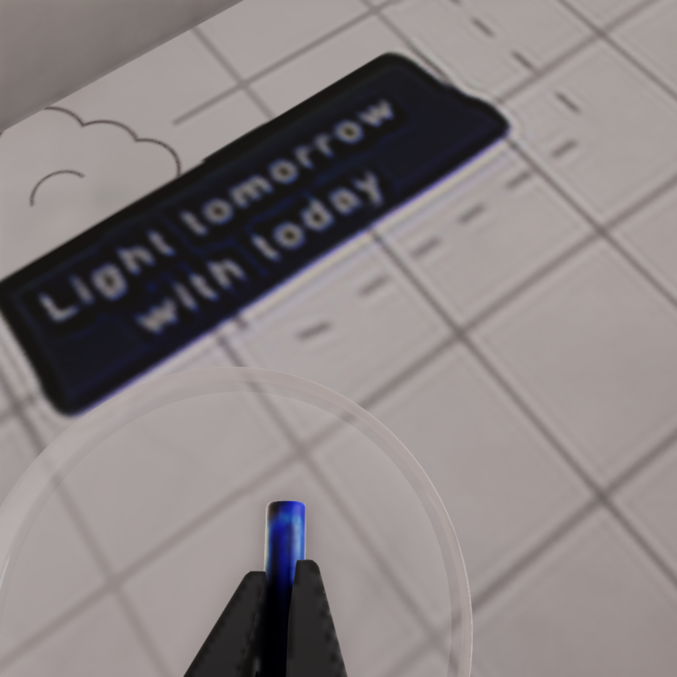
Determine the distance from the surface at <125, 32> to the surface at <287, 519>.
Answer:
approximately 5.8 inches
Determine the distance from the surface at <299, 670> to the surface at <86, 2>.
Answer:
approximately 6.6 inches
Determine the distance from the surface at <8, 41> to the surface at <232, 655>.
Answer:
approximately 6.2 inches
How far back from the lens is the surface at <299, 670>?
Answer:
approximately 3.0 inches
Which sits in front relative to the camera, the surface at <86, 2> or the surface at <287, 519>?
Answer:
the surface at <287, 519>
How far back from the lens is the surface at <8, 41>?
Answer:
approximately 6.2 inches
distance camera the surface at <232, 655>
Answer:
approximately 3.2 inches
